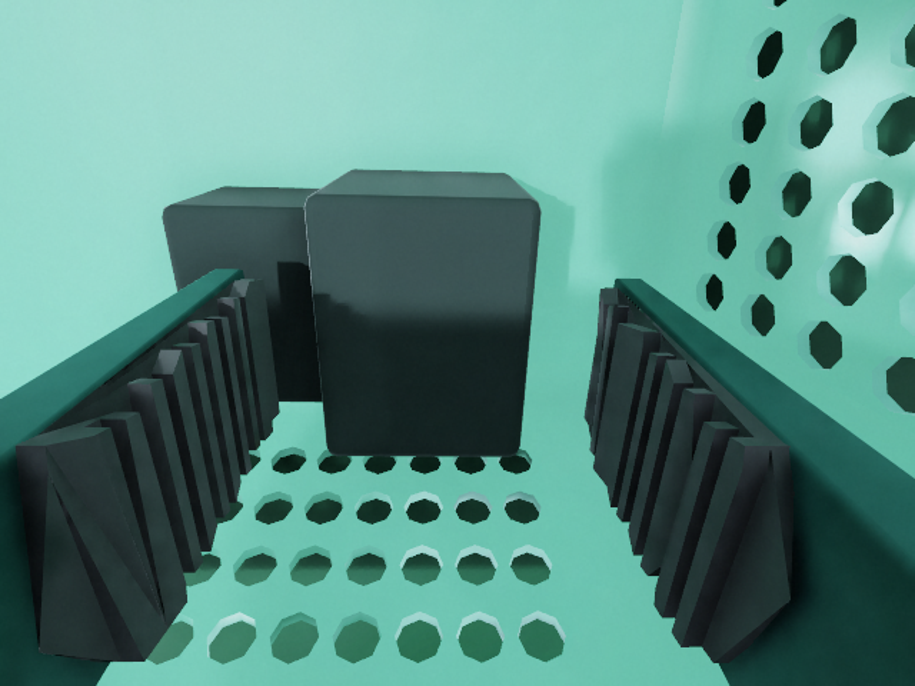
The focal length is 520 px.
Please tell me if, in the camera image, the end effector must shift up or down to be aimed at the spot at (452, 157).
It has to go up to point at the spot at (452, 157).
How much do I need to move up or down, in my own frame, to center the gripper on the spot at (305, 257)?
Just 11 mm up.
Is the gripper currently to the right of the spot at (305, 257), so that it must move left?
Yes
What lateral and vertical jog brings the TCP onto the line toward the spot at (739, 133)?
Approximately 56 mm right and 31 mm up.
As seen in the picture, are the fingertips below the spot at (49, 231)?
Yes.
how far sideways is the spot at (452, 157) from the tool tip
Probably 4 mm right.
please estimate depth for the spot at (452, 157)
108 mm from the camera.
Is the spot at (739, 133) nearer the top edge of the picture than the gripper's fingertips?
Yes.
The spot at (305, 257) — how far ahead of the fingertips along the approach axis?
Still 14 mm.
